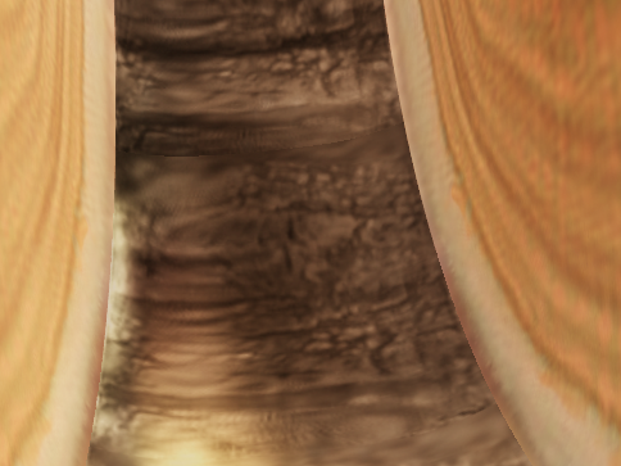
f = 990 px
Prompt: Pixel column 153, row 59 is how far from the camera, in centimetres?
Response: It's roughly 28.7 centimetres from the lens.

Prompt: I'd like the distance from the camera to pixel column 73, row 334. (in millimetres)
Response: Looks like 208 millimetres.

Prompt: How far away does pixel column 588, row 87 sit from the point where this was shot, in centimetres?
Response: 14.9 centimetres from the camera.

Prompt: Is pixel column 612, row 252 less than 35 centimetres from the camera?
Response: yep

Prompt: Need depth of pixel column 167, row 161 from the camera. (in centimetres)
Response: That's 27.0 centimetres.

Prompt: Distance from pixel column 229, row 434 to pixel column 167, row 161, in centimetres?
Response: That's roughly 9.6 centimetres.

